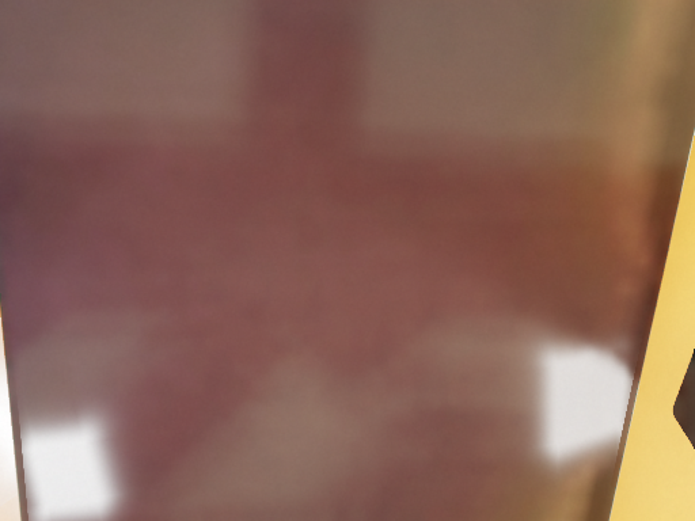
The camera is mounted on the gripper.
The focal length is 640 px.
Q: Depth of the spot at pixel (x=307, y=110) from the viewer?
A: Around 6.5 cm.
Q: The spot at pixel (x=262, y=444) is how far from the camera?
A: Around 7.6 cm.
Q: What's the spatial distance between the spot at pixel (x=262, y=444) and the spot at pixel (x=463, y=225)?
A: Around 3.5 cm.
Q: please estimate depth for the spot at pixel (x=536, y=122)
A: Around 6.7 cm.
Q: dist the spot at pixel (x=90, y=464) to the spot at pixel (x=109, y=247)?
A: Around 2.7 cm.
